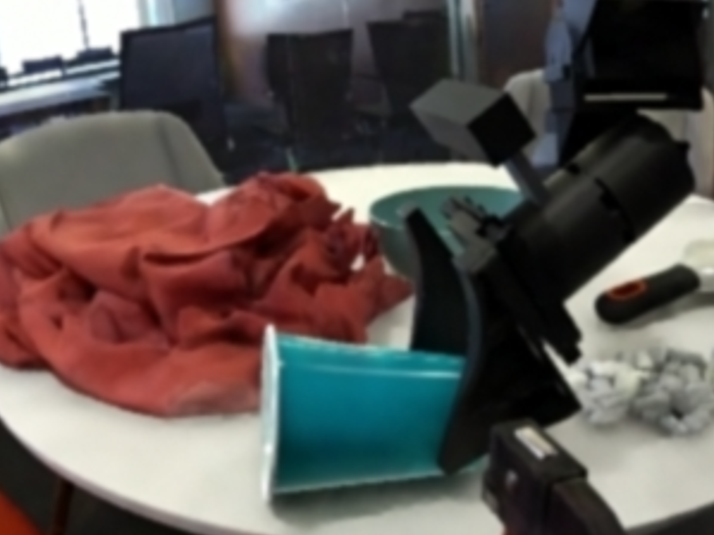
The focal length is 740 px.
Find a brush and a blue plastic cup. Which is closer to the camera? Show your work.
Brush: pixel (705, 256), depth ≈ 58.5 cm
Blue plastic cup: pixel (337, 438), depth ≈ 36.5 cm
Comparison: 36.5 < 58.5
Closer to the camera: blue plastic cup
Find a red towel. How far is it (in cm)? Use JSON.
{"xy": [113, 294], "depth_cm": 58.9}
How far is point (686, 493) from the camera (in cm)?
36.0
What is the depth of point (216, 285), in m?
0.53
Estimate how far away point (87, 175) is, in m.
1.40
